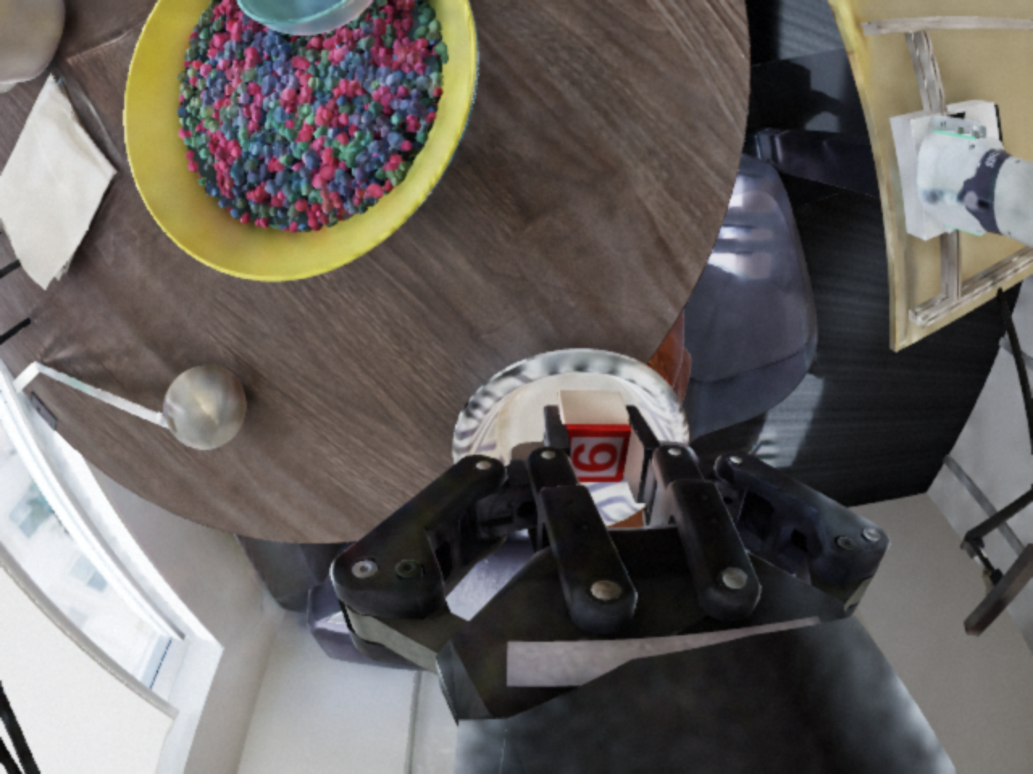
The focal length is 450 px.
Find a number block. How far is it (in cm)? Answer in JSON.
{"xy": [607, 447], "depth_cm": 15.2}
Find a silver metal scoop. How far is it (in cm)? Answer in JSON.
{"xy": [197, 400], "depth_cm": 24.8}
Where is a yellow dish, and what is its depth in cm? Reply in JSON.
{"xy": [147, 91], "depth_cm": 13.0}
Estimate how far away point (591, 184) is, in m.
0.230
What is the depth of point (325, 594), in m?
1.175
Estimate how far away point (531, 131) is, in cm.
21.4
